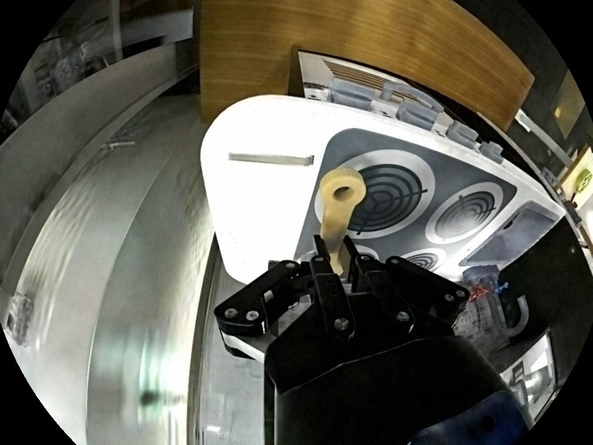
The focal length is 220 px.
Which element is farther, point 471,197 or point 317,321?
point 471,197

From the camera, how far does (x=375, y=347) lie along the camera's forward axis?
6.7 cm

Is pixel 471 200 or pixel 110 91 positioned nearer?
pixel 471 200

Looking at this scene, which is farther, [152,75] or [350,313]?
[152,75]

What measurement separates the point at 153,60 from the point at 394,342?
0.69 metres

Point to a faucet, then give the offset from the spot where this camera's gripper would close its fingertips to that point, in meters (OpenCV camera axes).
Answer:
[491, 299], offset (0.376, 0.140, 0.120)

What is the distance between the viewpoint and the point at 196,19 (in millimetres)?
466

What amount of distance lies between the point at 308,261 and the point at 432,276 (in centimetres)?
7.7

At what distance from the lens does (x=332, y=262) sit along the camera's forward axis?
0.19 meters

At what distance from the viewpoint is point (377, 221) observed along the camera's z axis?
0.686 feet

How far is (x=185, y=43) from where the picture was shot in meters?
0.48

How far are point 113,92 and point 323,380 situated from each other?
538 millimetres

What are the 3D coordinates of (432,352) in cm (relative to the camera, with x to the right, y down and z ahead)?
(3.0, 2.9, 3.5)

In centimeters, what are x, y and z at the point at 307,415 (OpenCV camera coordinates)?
(0.2, 4.4, 3.5)

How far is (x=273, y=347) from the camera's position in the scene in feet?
0.23

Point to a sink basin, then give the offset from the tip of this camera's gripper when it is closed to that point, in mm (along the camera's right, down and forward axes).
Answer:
[539, 219], offset (515, -27, 84)

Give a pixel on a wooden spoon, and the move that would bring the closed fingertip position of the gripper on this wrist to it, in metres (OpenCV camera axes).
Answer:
(334, 234), offset (0.000, -0.011, -0.018)

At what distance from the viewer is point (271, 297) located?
0.339ft

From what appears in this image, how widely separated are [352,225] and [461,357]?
186 millimetres

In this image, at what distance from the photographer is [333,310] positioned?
0.08 meters
